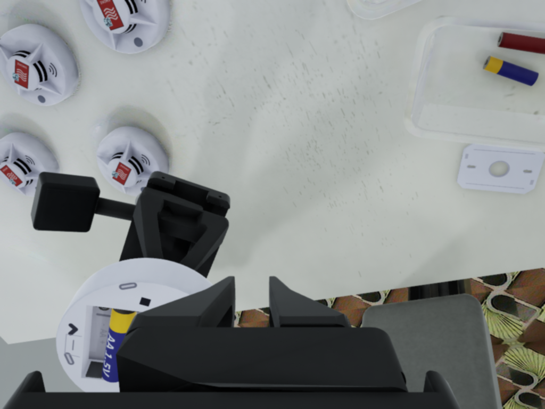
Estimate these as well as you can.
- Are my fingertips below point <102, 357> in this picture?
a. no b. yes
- a.
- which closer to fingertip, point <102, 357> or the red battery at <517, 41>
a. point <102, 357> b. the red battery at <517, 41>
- a.
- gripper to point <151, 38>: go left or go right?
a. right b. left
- b.
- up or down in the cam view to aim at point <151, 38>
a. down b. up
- b.
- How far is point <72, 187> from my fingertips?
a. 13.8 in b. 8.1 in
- b.
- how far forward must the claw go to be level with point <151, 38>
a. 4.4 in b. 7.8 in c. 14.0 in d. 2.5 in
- c.
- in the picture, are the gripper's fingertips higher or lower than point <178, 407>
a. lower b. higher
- b.
